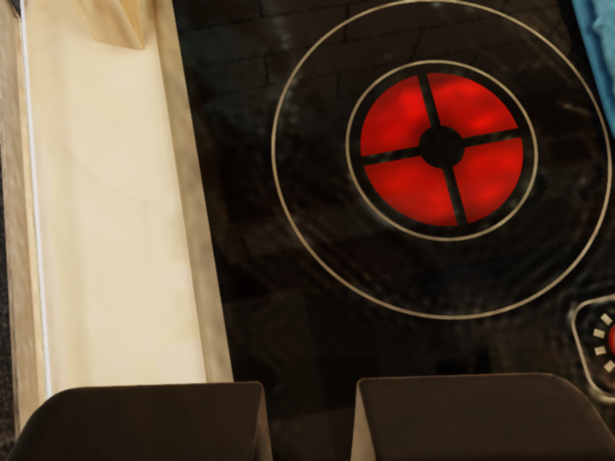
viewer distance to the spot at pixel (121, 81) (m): 0.191
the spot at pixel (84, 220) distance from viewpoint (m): 0.180
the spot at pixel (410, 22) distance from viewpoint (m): 0.193
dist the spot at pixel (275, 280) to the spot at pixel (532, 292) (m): 0.076
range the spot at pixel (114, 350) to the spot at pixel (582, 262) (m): 0.143
